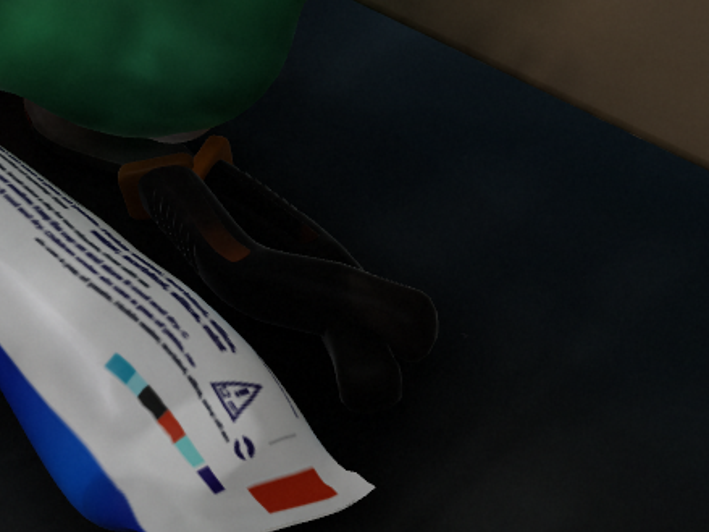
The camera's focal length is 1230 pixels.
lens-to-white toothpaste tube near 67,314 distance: 23.4 cm
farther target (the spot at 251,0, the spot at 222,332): The spot at 251,0
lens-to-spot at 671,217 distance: 30.3 cm
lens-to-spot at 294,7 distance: 29.2 cm
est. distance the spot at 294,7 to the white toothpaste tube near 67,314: 10.0 cm
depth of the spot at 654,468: 24.5 cm
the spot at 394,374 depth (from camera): 24.0 cm
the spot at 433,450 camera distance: 24.7 cm
